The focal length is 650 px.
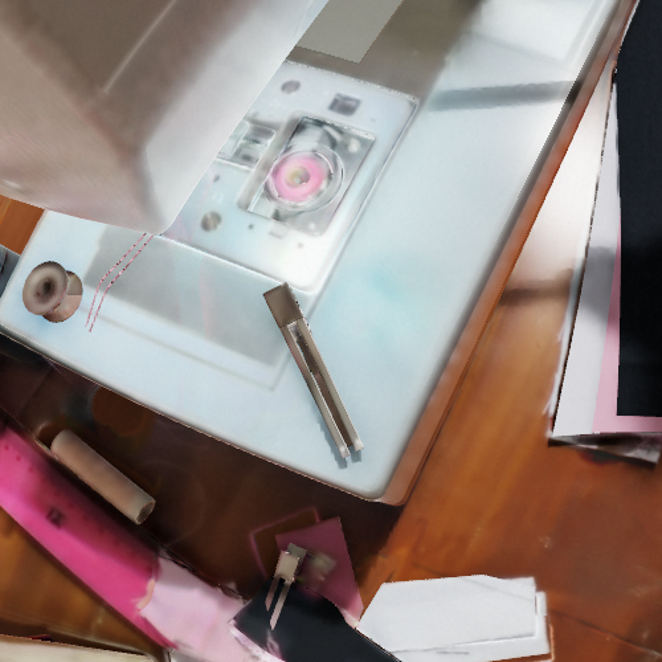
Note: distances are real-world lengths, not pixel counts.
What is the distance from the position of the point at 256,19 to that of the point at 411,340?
0.392 ft

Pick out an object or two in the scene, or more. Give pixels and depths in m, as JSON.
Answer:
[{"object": "small tan cylinder", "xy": [74, 446], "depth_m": 0.293}, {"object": "pink fabric strip", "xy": [199, 607], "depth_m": 0.267}, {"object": "long pink ruler", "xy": [41, 482], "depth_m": 0.299}]

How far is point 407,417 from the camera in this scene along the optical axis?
197mm

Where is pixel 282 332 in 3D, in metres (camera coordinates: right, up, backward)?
(-0.015, 0.000, -0.205)

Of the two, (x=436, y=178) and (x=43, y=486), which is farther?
(x=43, y=486)

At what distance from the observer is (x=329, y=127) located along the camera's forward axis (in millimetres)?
230

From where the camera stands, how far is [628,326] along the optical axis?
26.8 centimetres

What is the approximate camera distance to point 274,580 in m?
0.27

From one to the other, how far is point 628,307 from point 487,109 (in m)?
0.12

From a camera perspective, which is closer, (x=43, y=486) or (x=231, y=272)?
(x=231, y=272)

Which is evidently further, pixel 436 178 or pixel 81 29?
pixel 436 178

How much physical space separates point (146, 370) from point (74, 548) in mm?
130

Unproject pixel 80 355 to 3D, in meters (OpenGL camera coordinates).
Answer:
(-0.090, -0.006, -0.223)

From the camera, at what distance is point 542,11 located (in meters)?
0.23

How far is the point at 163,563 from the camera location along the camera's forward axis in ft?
0.91

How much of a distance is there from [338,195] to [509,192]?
0.189ft

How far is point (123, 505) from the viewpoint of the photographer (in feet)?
0.92

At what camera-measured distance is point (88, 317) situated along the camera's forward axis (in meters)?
0.22
